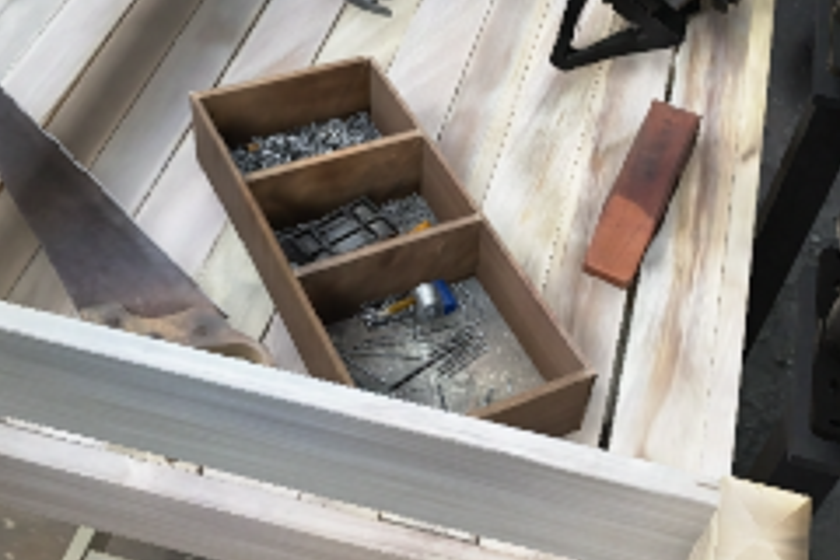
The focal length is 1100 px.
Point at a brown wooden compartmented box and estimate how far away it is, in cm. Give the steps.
Position in the image: (393, 267)
Endpoints: (287, 330), (473, 199)
Apparent size = √((473 - 287)² + (330 - 199)²) = 228 px
Real size ≈ 17.9 cm
Depth = focal length × real size / apparent size = 1100 × 17.9 / 228 = 86.4 cm
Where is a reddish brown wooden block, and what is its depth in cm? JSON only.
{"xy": [635, 208], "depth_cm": 96.0}
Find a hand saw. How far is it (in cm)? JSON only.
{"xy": [99, 229], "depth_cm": 88.6}
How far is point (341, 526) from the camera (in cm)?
76.0
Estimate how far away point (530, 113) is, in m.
1.054
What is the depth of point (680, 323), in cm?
91.2
